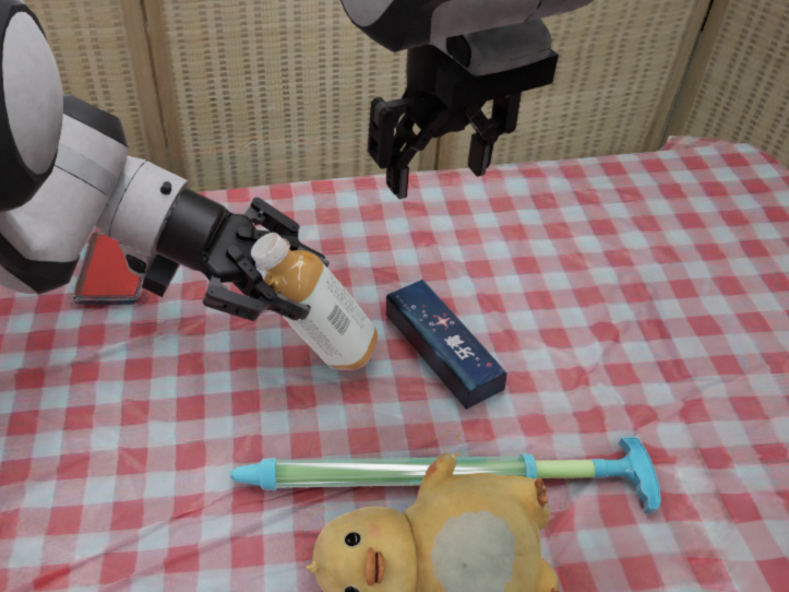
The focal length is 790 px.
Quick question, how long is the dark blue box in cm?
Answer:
16.4
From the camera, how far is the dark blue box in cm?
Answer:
83.6
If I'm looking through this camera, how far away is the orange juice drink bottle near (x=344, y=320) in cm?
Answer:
83.5
